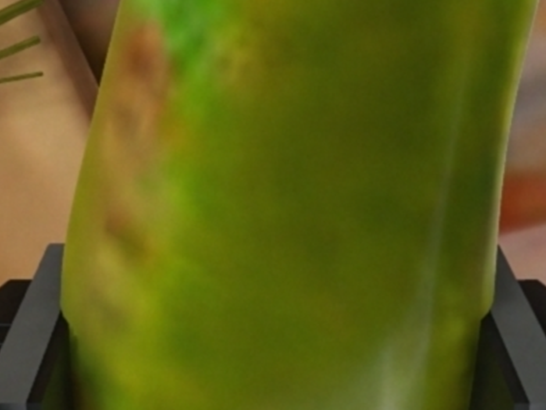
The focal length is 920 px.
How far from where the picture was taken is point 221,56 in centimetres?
8.9

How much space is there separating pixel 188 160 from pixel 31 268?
0.548 feet

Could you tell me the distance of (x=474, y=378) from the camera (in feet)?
0.369

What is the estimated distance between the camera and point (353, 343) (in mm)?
103

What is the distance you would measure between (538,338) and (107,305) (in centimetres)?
4.8

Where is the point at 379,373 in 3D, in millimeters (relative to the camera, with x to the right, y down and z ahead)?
(12, 19, 105)

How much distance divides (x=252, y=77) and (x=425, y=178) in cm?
2.1

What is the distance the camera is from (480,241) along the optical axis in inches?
4.04

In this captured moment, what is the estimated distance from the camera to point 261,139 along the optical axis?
9.2cm

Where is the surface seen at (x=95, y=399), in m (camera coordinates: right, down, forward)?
(-0.020, 0.022, 0.107)

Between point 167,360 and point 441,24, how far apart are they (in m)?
0.047

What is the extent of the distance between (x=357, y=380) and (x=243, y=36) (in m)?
0.041

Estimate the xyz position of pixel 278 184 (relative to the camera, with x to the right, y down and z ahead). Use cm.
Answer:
(0.1, -0.2, 9.4)

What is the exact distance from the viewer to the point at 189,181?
9.4 centimetres

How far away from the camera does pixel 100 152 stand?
0.100 metres

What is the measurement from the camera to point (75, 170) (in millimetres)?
235

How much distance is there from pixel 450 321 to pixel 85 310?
0.041 metres

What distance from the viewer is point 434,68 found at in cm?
9.0
